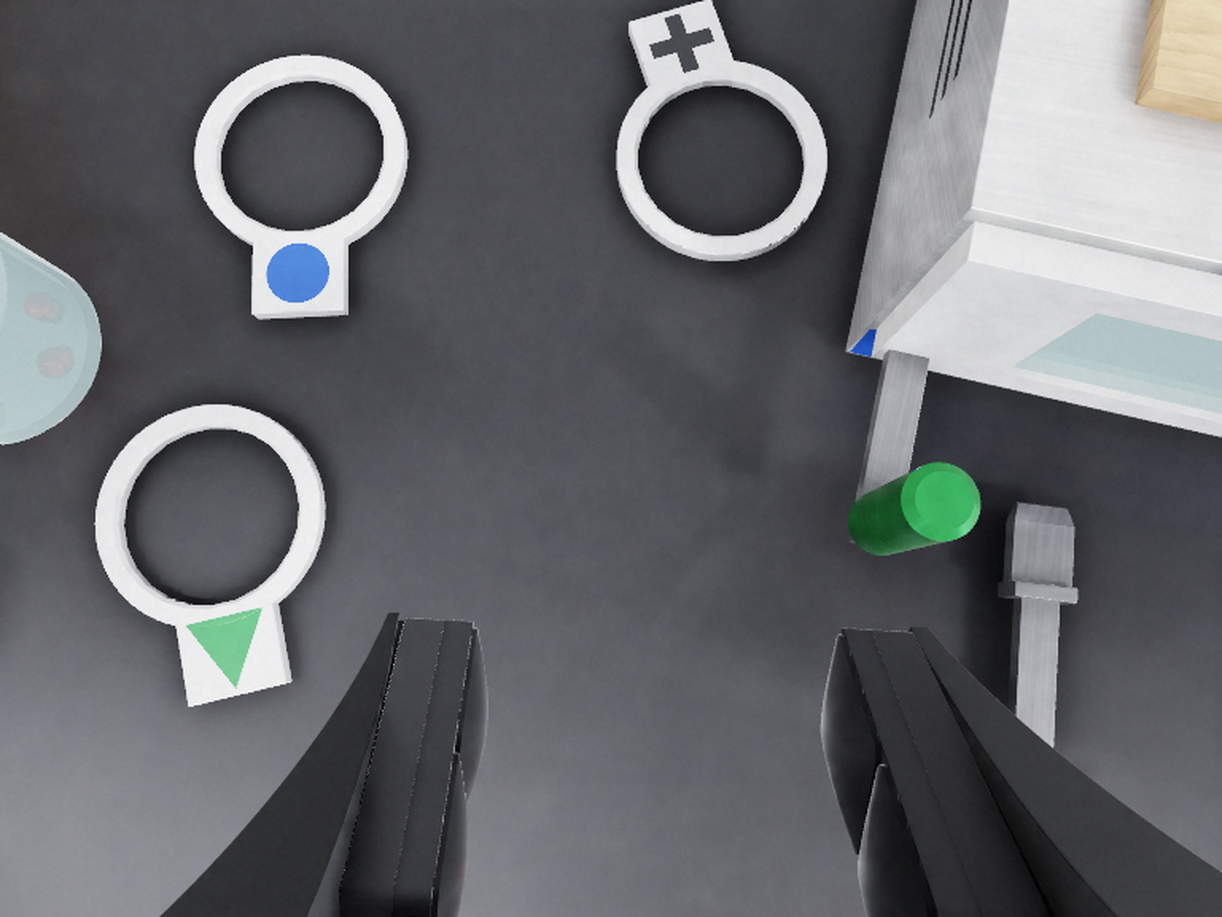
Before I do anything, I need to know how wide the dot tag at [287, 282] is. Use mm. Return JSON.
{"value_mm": 58}

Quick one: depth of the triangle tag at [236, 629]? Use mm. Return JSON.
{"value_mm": 244}

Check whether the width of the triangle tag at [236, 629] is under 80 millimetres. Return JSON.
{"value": true}

